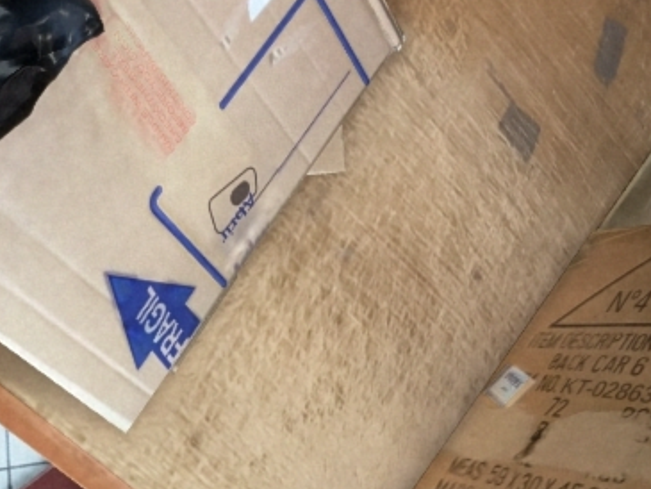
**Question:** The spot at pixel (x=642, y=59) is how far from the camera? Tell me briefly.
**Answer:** Around 94.9cm.

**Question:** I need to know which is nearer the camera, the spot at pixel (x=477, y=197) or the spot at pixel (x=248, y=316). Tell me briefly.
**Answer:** The spot at pixel (x=248, y=316).

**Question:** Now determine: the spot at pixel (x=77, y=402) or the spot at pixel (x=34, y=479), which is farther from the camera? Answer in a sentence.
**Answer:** The more distant is the spot at pixel (x=34, y=479).

